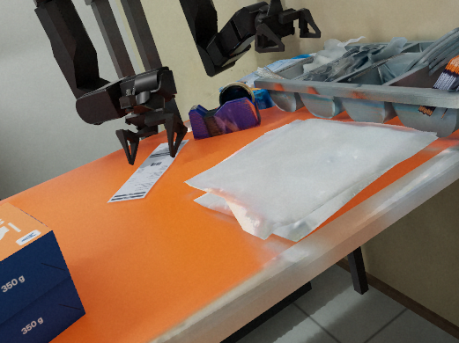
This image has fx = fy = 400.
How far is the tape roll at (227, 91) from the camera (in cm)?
92.5
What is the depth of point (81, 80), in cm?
108.8
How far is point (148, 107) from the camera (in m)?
0.835
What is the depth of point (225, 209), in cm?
57.7
